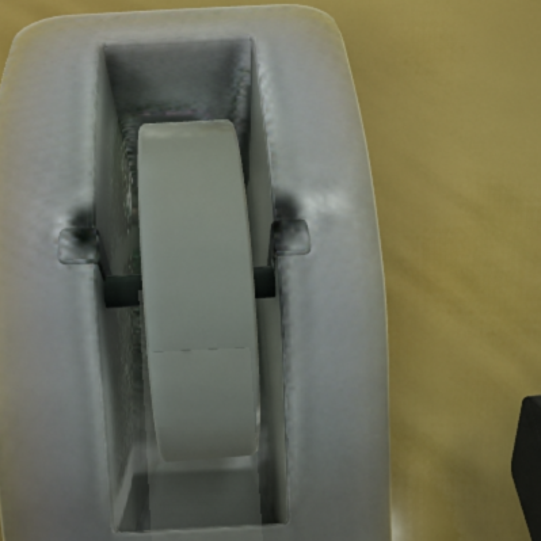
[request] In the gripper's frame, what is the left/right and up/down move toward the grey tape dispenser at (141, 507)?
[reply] 0.9 centimeters left / 1.8 centimeters down
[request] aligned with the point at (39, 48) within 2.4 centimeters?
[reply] No
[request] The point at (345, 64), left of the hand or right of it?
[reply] Right
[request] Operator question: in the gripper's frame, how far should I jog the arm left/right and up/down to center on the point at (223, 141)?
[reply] 0.3 centimeters right / 4.5 centimeters up
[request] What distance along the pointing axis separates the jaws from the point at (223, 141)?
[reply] Approx. 0.5 centimeters
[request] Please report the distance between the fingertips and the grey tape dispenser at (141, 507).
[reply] Approx. 2.2 centimeters
